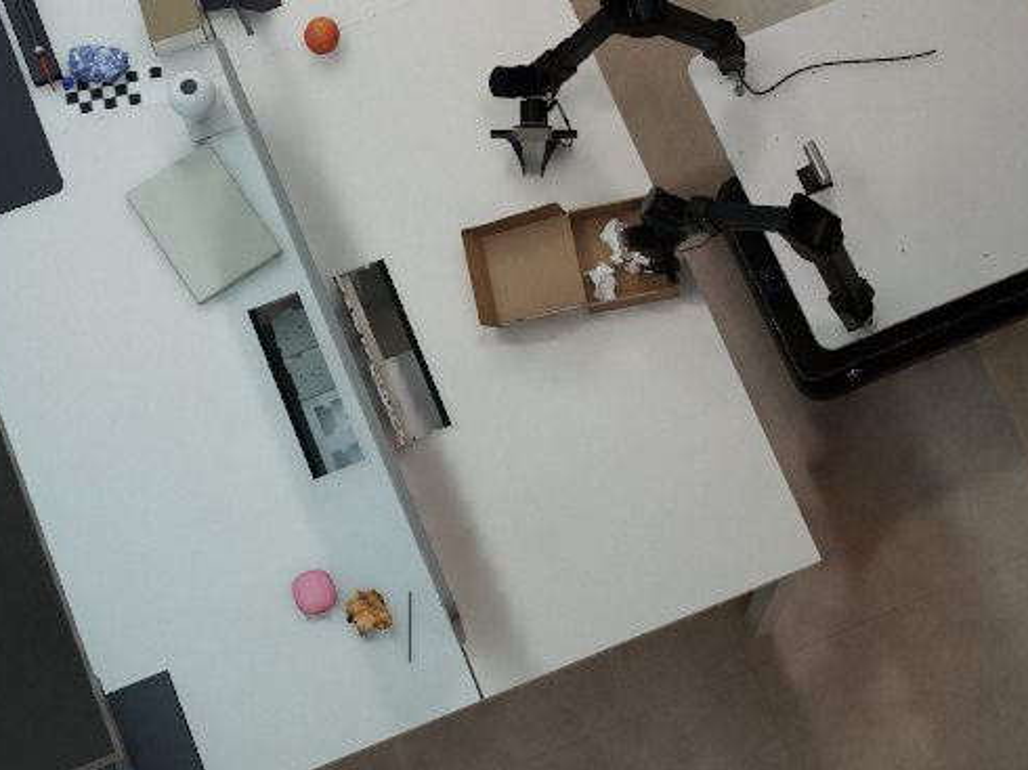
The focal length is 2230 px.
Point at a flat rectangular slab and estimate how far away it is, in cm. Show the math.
Pixel: (223, 225)
Edges: (167, 168), (242, 280)
Span in the image = sqrt((242 - 167)^2 + (280 - 168)^2) = 135 px
Actual span: about 28.6 cm
Depth = focal length * actual span / span in the image = 2230 * 28.6 / 135 = 472.4 cm
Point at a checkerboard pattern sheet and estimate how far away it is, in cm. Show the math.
Pixel: (152, 89)
Edges: (63, 98), (165, 81)
Span in the image = sqrt((165 - 63)^2 + (98 - 81)^2) = 103 px
Actual span: about 21.1 cm
Depth = focal length * actual span / span in the image = 2230 * 21.1 / 103 = 456.8 cm
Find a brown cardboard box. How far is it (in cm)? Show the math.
Pixel: (508, 282)
Edges: (559, 203), (579, 306)
Span in the image = sqrt((579 - 559)^2 + (306 - 203)^2) = 105 px
Actual span: about 20.9 cm
Depth = focal length * actual span / span in the image = 2230 * 20.9 / 105 = 443.9 cm
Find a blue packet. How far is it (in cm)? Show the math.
Pixel: (101, 57)
Edges: (67, 61), (129, 67)
Span in the image = sqrt((129 - 67)^2 + (67 - 61)^2) = 62 px
Actual span: about 12.5 cm
Depth = focal length * actual span / span in the image = 2230 * 12.5 / 62 = 449.6 cm
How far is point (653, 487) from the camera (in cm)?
435.6
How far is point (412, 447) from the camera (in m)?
4.375
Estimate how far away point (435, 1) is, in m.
4.629
